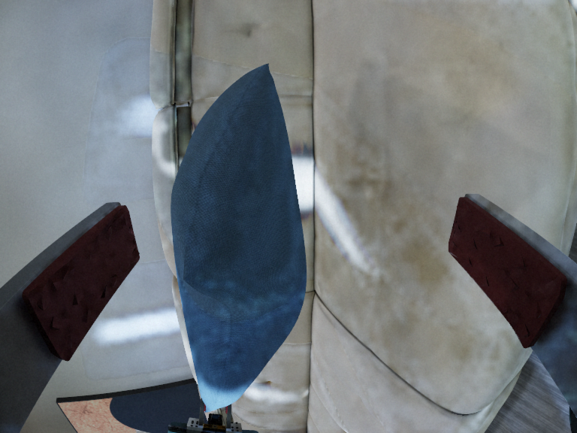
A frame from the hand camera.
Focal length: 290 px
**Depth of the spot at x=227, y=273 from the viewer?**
15.9 cm

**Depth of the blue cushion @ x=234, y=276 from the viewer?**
16.4 cm

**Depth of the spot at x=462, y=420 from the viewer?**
43.1 cm

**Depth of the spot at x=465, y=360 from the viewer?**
41.5 cm

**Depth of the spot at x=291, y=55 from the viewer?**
71.9 cm

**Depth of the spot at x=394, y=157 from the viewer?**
51.2 cm

